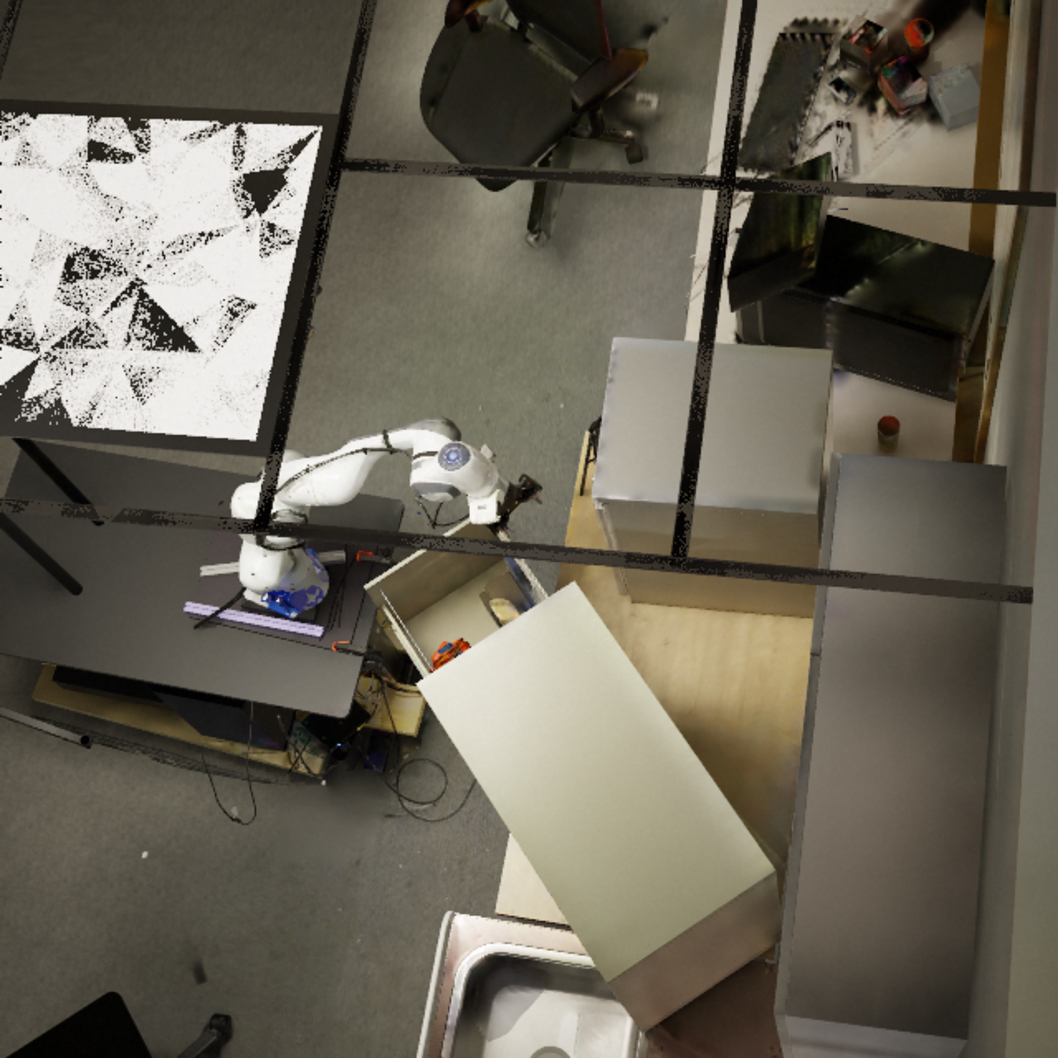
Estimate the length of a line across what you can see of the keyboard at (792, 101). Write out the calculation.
True span: about 15.0 cm
Endpoints: (760, 91), (811, 108)
Span in the image = sqrt((811 - 760)^2 + (108 - 91)^2) = 54 px
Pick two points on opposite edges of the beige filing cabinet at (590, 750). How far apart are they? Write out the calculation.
True span: about 38.1 cm
Endpoints: (498, 813), (660, 704)
Span in the image = sqrt((660 - 498)^2 + (813 - 704)^2) = 195 px
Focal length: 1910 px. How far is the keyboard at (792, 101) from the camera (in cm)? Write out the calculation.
Distance from the camera = focal length * true span / span in the image = 1910 * 15.0 / 54 = 530.6 cm
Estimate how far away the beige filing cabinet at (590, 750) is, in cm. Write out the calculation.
Distance from the camera = focal length * true span / span in the image = 1910 * 38.1 / 195 = 373.2 cm
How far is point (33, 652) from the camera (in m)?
5.01
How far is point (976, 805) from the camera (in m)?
3.14
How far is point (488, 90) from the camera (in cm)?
575.2
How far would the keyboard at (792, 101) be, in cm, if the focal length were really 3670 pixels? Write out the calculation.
Distance from the camera = focal length * true span / span in the image = 3670 * 15.0 / 54 = 1019.4 cm
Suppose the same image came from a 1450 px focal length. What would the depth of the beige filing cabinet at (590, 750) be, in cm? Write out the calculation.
Distance from the camera = focal length * true span / span in the image = 1450 * 38.1 / 195 = 283.3 cm
